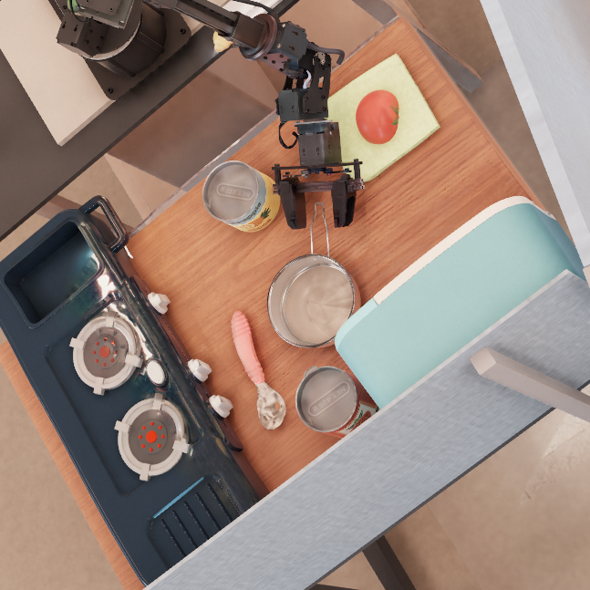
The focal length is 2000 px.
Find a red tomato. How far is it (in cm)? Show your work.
Position in the image: (374, 112)
Edge pixels: (377, 90), (377, 143)
Apparent span = 143 - 90 = 53 px
True span: about 5.5 cm
Distance from the camera = focal length * true span / apparent span = 2000 * 5.5 / 53 = 207.5 cm
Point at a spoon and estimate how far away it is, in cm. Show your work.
Position in the image: (251, 362)
Edge pixels: (239, 310), (277, 426)
Apparent span = sqrt((277 - 239)^2 + (426 - 310)^2) = 122 px
True span: about 13.1 cm
Distance from the camera = focal length * true span / apparent span = 2000 * 13.1 / 122 = 214.8 cm
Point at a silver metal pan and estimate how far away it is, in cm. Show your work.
Position in the image: (304, 310)
Edge pixels: (287, 262), (360, 303)
Apparent span = sqrt((360 - 287)^2 + (303 - 262)^2) = 84 px
True span: about 8.9 cm
Distance from the camera = focal length * true span / apparent span = 2000 * 8.9 / 84 = 211.9 cm
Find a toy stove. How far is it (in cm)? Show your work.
Position in the image: (84, 358)
Edge pixels: (53, 427), (187, 351)
Apparent span = sqrt((187 - 53)^2 + (427 - 351)^2) = 154 px
True span: about 16.9 cm
Distance from the camera = focal length * true span / apparent span = 2000 * 16.9 / 154 = 219.5 cm
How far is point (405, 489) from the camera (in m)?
2.031
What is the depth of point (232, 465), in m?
2.053
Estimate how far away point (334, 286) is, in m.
2.084
